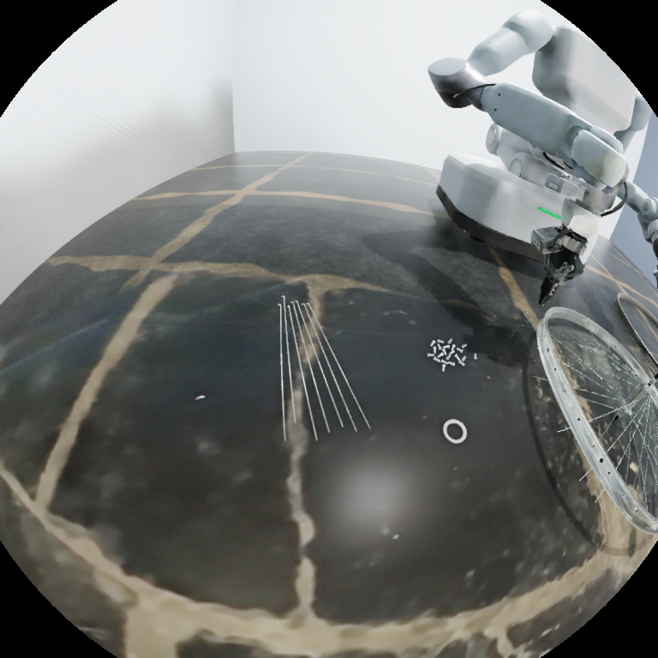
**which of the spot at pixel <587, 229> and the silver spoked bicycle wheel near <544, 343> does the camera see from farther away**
The silver spoked bicycle wheel near <544, 343>

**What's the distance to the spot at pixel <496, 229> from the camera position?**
About 64.4 centimetres

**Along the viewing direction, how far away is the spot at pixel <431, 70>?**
About 35.1 centimetres

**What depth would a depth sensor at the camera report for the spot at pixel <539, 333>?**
About 42.6 centimetres

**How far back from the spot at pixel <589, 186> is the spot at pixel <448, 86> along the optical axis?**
About 12.9 centimetres

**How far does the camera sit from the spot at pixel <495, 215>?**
About 62.2 centimetres

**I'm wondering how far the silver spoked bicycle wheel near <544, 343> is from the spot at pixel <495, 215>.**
About 42.8 centimetres

